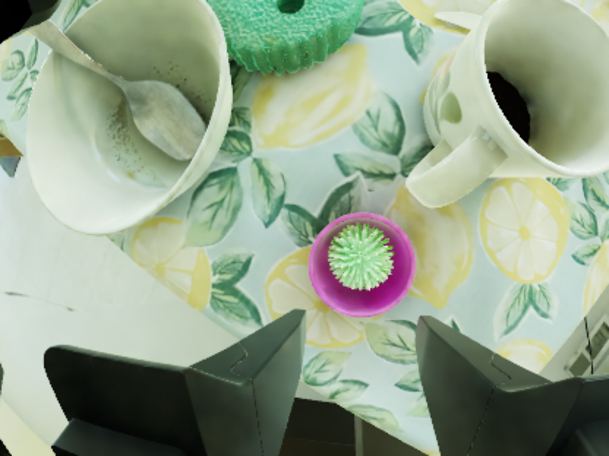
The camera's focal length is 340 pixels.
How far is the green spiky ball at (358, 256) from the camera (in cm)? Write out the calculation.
True size ≈ 3.6 cm
Opposite edges: (330, 266), (392, 246)
Size in the image = sqrt((392 - 330)^2 + (266 - 246)^2) = 65 px
Depth = focal length * true size / size in the image = 340 * 3.6 / 65 = 18.8 cm
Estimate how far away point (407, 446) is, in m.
0.401
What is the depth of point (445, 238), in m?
0.214
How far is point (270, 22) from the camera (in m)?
0.144
